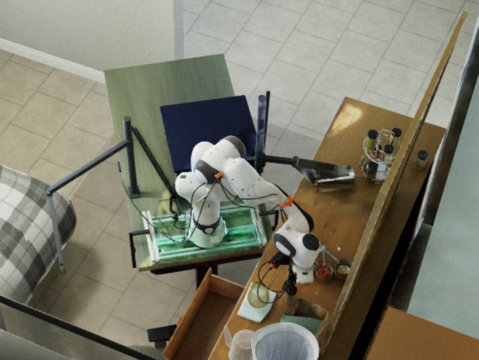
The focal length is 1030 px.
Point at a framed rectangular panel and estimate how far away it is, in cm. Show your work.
Location: (370, 226)
Opposite edges: (330, 319), (468, 11)
Size in pixels = sqrt((468 - 330)^2 + (319 - 11)^2) = 338 px
Real size ≈ 119.7 cm
Depth = focal length * real size / size in pixels = 1030 * 119.7 / 338 = 364.8 cm
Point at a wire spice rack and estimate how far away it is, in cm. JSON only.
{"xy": [385, 170], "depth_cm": 457.7}
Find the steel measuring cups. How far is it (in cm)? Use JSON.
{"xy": [348, 262], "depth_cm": 430.8}
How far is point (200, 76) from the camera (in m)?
5.130
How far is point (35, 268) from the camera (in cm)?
478.0
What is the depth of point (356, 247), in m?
4.381
